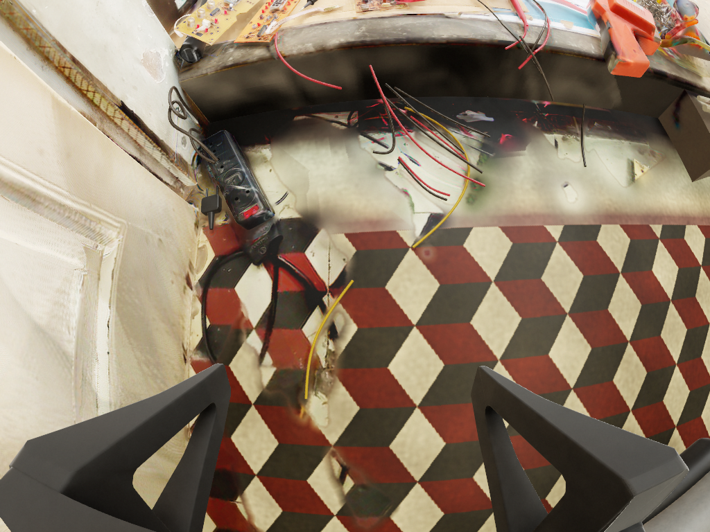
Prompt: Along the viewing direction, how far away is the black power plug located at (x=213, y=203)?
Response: 49 cm.

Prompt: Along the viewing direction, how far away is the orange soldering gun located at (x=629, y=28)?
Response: 32 cm.

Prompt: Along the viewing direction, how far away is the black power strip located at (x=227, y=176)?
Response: 48 cm.

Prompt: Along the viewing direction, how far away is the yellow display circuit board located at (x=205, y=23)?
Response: 39 cm.

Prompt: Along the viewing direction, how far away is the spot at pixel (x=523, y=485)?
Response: 8 cm.

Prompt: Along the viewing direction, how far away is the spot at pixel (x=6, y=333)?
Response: 17 cm.

